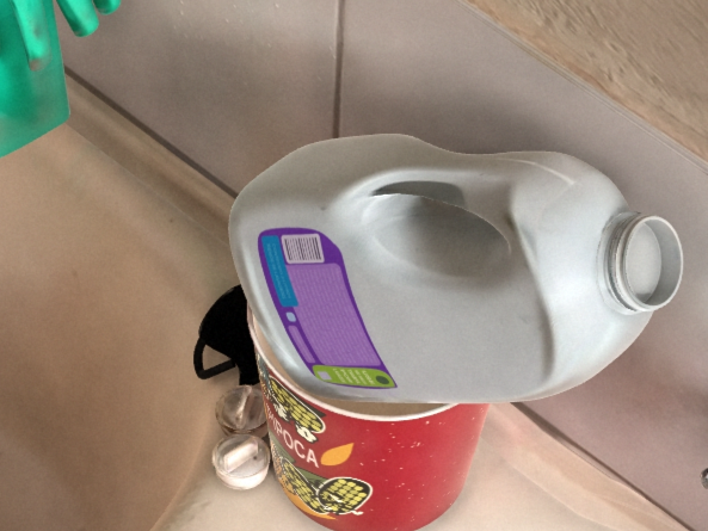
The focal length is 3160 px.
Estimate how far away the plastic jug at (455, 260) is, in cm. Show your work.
True size ≈ 14.7 cm
Edge pixels: (455, 152), (455, 403)
Size in pixels = 403 - 152 = 251 px
Depth = focal length · true size / size in pixels = 3160 · 14.7 / 251 = 185.1 cm
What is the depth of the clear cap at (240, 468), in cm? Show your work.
True size ≈ 3.9 cm
Edge pixels: (240, 433), (240, 490)
Size in pixels = 490 - 433 = 57 px
Depth = focal length · true size / size in pixels = 3160 · 3.9 / 57 = 216.2 cm
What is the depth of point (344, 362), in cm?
186.8
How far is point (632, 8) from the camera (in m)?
1.700
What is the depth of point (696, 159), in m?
1.739
